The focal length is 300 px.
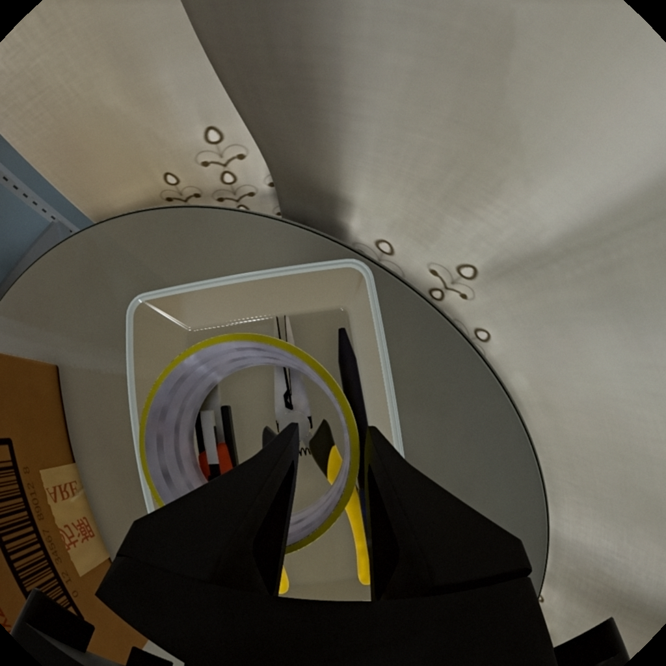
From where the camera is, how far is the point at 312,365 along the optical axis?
4.14 inches

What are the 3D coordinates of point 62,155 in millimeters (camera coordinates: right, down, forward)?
(-167, -110, 112)

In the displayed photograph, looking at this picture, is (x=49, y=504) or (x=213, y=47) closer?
(x=213, y=47)

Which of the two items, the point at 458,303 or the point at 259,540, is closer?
the point at 259,540

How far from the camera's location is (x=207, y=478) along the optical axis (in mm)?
137

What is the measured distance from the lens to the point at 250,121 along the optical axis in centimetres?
8.4

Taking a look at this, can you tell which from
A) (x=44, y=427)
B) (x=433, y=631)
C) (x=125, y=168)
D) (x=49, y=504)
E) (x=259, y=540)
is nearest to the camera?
(x=433, y=631)

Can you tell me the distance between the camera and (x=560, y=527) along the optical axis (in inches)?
5.55

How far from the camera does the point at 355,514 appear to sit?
0.133 metres

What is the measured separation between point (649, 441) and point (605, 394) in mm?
30

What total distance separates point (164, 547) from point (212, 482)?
0.024 m

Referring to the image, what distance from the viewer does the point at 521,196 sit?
0.073m

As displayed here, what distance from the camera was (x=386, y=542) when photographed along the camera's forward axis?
8.0 centimetres

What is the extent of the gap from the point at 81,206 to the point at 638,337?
0.328 metres

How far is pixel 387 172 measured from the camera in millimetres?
98

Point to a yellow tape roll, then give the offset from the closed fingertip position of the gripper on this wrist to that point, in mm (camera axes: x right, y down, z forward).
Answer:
[173, 403], offset (-69, -9, 4)

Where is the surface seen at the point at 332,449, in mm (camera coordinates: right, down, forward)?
(0, 57, 141)

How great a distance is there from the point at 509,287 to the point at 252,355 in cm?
12.0
